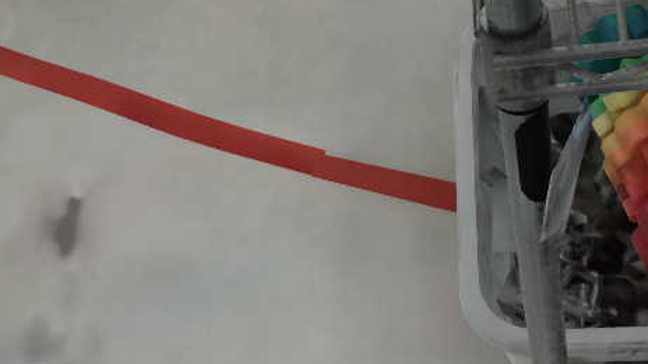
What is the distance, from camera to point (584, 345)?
91.0 centimetres

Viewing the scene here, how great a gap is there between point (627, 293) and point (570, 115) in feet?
0.615

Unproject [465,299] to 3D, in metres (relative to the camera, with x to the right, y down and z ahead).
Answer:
(0.113, 0.094, 0.950)

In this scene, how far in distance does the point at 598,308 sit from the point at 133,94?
76.1cm

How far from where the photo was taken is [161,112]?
1509 mm

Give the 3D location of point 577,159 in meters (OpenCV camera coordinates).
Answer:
(0.113, -0.010, 0.534)

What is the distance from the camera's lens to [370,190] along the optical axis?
4.494 ft

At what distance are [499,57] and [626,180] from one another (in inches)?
17.68

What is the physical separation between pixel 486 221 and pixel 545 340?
1.100ft

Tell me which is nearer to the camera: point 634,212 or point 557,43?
point 634,212

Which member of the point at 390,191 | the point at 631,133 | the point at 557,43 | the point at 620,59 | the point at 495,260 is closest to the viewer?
the point at 631,133

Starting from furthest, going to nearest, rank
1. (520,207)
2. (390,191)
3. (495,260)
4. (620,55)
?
(390,191), (495,260), (520,207), (620,55)

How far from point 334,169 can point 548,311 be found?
2.423ft

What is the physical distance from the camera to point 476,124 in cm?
106.5

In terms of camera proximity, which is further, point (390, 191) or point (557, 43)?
point (390, 191)

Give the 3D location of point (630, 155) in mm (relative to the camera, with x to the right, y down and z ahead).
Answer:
(237, -20, 924)

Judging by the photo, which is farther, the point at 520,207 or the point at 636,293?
the point at 636,293

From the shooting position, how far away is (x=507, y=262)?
3.610 feet

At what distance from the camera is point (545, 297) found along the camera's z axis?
2.172 feet

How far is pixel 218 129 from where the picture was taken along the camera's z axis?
57.99 inches

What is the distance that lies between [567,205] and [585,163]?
0.531m

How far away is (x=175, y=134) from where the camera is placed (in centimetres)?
148.2

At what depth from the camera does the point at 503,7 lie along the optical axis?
0.482 meters
